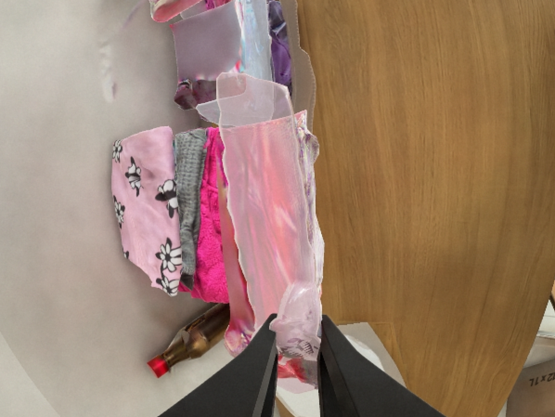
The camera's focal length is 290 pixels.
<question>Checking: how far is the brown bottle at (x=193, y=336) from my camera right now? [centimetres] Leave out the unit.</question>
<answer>42.2</answer>
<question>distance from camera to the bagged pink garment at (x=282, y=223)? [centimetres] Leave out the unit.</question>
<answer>9.5</answer>
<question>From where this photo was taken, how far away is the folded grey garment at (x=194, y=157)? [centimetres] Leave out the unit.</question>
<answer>27.2</answer>
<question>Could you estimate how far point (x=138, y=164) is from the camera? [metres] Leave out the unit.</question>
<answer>0.300</answer>
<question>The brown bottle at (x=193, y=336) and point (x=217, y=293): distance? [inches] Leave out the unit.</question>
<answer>6.4</answer>
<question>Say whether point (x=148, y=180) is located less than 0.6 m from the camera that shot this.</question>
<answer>Yes</answer>
